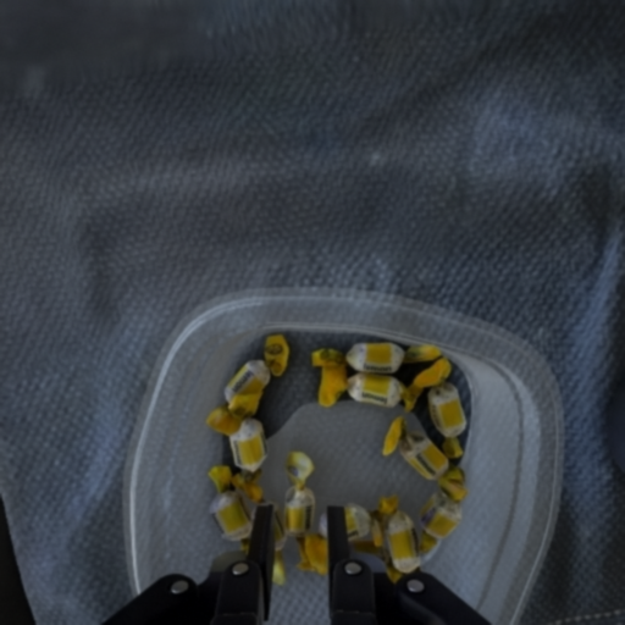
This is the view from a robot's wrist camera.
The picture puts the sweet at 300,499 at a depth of 22.0 cm.
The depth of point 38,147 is 21.1 cm.
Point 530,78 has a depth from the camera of 21.2 cm.
